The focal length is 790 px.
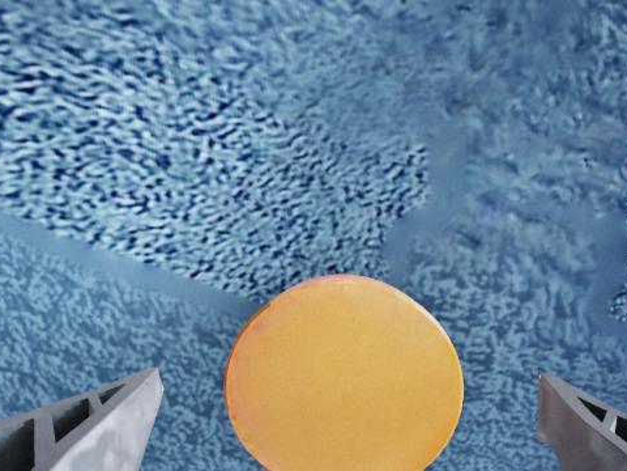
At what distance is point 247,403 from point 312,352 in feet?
0.05

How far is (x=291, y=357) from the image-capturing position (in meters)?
0.13

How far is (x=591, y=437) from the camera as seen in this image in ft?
0.31

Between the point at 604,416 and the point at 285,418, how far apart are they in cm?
5.3

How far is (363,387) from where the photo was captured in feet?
0.43

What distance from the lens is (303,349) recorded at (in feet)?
0.43

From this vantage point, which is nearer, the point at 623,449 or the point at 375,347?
the point at 623,449

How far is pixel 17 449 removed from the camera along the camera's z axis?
9.4 centimetres

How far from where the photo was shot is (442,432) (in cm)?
13.3

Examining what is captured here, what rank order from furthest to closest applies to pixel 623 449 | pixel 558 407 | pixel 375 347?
pixel 375 347, pixel 558 407, pixel 623 449

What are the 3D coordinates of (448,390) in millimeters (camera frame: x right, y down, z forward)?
(22, 26, 131)

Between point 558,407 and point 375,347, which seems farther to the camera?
point 375,347

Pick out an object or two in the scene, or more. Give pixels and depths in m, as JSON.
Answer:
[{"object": "orange half-dome", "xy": [288, 373], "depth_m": 0.131}]

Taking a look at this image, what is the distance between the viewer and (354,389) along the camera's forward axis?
5.18 inches

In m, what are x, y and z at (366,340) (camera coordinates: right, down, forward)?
(0.009, 0.017, 0.129)

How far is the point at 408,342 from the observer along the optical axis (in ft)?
0.42
